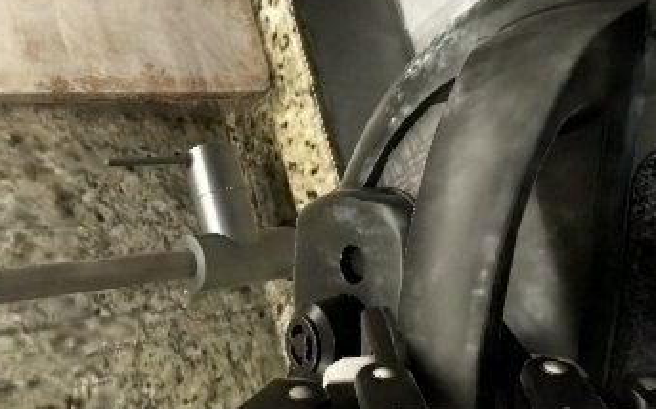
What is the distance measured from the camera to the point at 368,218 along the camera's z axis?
0.212m

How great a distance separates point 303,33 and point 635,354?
41.5cm

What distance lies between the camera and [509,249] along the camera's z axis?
0.430 feet

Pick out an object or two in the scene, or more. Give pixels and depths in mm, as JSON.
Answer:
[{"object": "faucet handle", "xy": [222, 174], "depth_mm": 482}]

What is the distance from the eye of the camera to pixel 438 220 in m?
0.144

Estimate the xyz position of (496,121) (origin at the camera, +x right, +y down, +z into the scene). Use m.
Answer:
(0.040, -0.019, 0.145)

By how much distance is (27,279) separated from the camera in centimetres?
36.8

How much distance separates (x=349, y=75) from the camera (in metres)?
0.536

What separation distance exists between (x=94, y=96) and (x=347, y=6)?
241 millimetres

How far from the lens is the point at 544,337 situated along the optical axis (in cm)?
16.0

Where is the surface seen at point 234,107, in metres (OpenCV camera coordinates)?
(-0.089, -0.088, 0.585)

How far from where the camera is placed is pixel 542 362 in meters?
0.122

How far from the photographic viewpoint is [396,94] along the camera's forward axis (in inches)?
8.85
